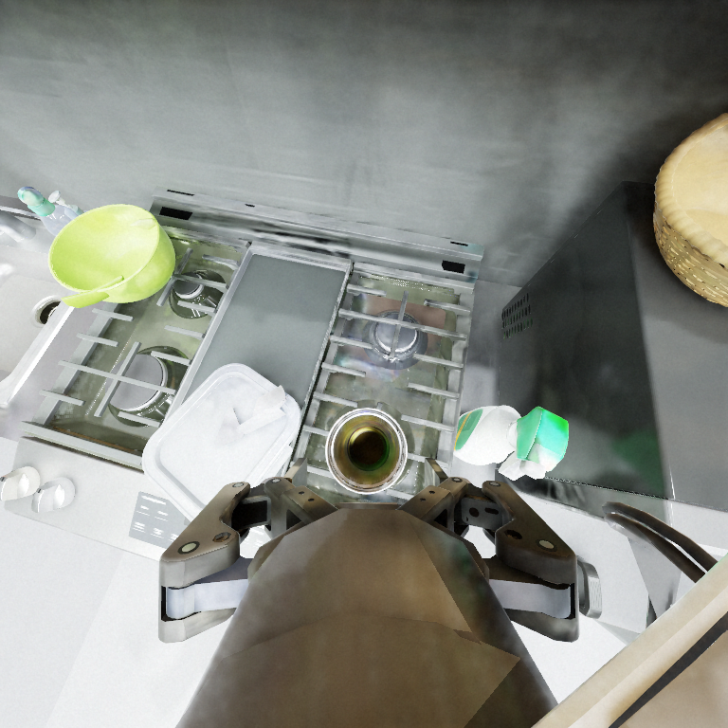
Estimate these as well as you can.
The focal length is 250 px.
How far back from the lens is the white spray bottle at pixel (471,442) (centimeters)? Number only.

38.0

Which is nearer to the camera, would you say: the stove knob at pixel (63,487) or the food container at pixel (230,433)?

food container

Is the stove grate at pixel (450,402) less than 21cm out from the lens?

No

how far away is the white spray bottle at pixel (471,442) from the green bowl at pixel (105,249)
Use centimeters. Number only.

79.8

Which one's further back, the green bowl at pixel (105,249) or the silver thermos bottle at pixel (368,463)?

green bowl

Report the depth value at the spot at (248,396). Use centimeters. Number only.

39.9

